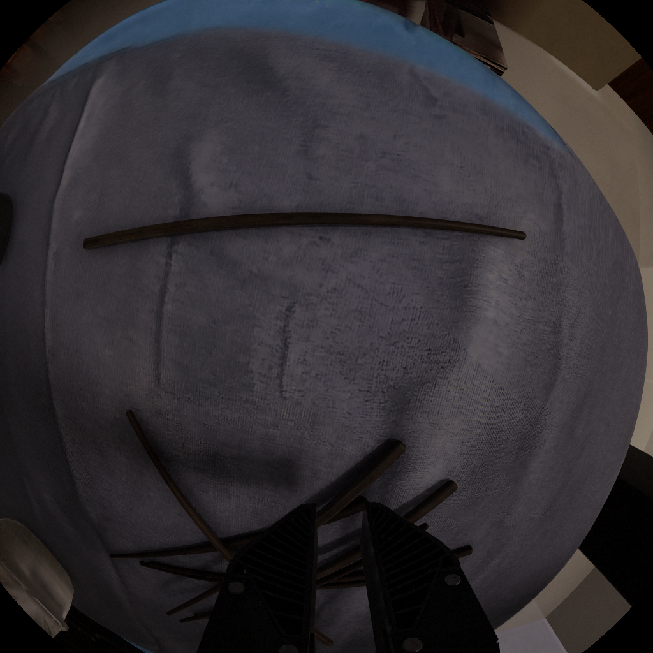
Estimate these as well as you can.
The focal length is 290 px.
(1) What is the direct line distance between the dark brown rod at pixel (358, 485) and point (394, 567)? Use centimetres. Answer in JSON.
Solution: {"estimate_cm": 7}
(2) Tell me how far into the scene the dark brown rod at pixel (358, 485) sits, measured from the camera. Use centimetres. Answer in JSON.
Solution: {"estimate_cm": 13}
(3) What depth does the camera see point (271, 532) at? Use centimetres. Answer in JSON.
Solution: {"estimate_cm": 8}
